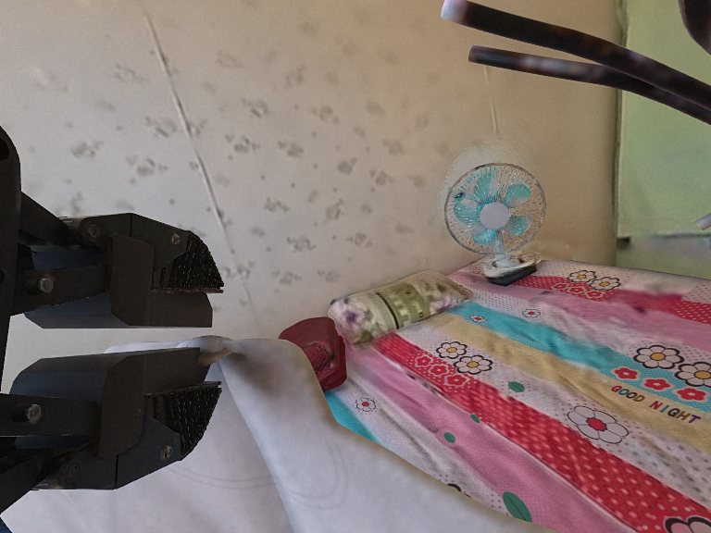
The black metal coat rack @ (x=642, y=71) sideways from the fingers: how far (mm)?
Probably 290 mm to the right.

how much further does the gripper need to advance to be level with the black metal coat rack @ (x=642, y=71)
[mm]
113 mm in the pointing direction.

